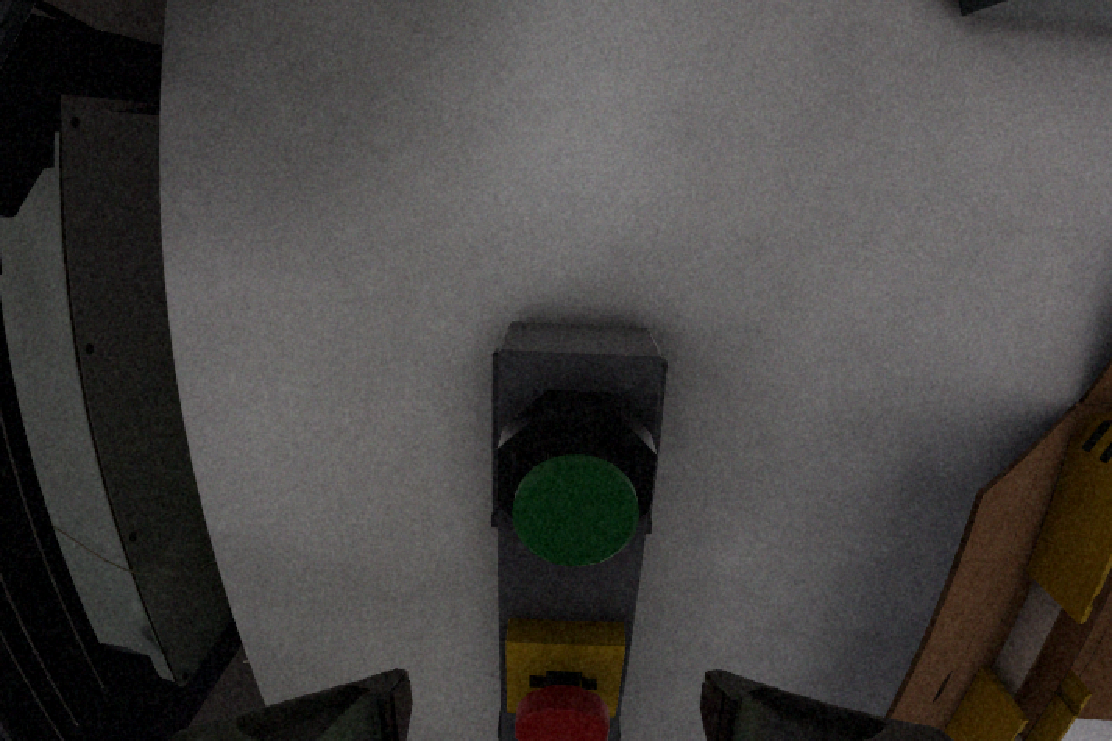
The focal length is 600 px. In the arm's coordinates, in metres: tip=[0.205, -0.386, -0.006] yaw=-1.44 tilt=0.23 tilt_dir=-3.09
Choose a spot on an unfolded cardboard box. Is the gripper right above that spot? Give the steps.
Unfolded cardboard box: at (1022, 506)
Spot straight below the gripper: (562, 543)
Gap right in the image ≈ 0.183 m
Gap up in the image ≈ -0.004 m
Image right, in the arm's axes = (cos(yaw), sin(yaw)) = (cos(-1.44), sin(-1.44)) = (0.130, -0.991)
Image up, in the arm's axes = (-sin(yaw), cos(yaw)) = (0.991, 0.130)
Move = gap right * image right + gap up * image up = 0.183 * (0.130, -0.991) + (-0.004) * (0.991, 0.130) = (0.020, -0.182) m
Goal = tip + move = (0.205, -0.386) + (0.020, -0.182) = (0.225, -0.568) m
Distance to move = sqrt(0.020^2 + (-0.182)^2) = 0.183 m
Lined up (within 0.02 m)? 0.183 >= 0.02, so no
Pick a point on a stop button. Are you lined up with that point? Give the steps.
Stop button: at (565, 709)
Spot straight below the gripper: (562, 543)
Gap right in the image ≈ 0.002 m
Gap up in the image ≈ -0.041 m
Image right, in the arm's axes = (cos(yaw), sin(yaw)) = (cos(-1.44), sin(-1.44)) = (0.130, -0.991)
Image up, in the arm's axes = (-sin(yaw), cos(yaw)) = (0.991, 0.130)
Move = gap right * image right + gap up * image up = 0.002 * (0.130, -0.991) + (-0.041) * (0.991, 0.130) = (-0.040, -0.007) m
Goal = tip + move = (0.205, -0.386) + (-0.040, -0.007) = (0.165, -0.393) m
Distance to move = sqrt((-0.040)^2 + (-0.007)^2) = 0.041 m
Lined up (within 0.02 m)? 0.041 >= 0.02, so no
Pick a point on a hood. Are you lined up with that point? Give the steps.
Hood: at (1070, 576)
Spot straight below the gripper: (562, 543)
Gap right in the image ≈ 0.240 m
Gap up in the image ≈ -0.054 m
Image right, in the arm's axes = (cos(yaw), sin(yaw)) = (cos(-1.44), sin(-1.44)) = (0.130, -0.991)
Image up, in the arm's axes = (-sin(yaw), cos(yaw)) = (0.991, 0.130)
Move = gap right * image right + gap up * image up = 0.240 * (0.130, -0.991) + (-0.054) * (0.991, 0.130) = (-0.022, -0.245) m
Goal = tip + move = (0.205, -0.386) + (-0.022, -0.245) = (0.183, -0.631) m
Distance to move = sqrt((-0.022)^2 + (-0.245)^2) = 0.246 m
Lined up (within 0.02 m)? 0.246 >= 0.02, so no
